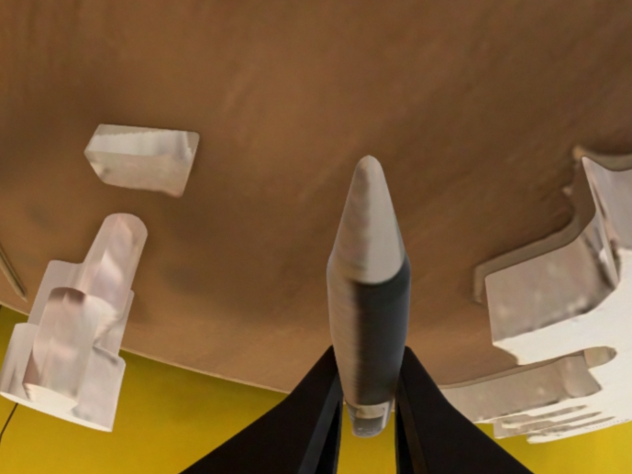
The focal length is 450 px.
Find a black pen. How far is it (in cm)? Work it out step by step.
Location: (368, 336)
Endpoints: (328, 296), (410, 296)
Size in pixels = 410 − 328 = 82 px
Real size ≈ 1.2 cm
Depth = focal length × real size ÷ size in pixels = 450 × 1.2 ÷ 82 = 6.6 cm
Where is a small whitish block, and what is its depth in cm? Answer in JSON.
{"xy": [149, 153], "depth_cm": 7.1}
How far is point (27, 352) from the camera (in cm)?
9.8
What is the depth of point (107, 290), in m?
0.084
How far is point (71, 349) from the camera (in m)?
0.075
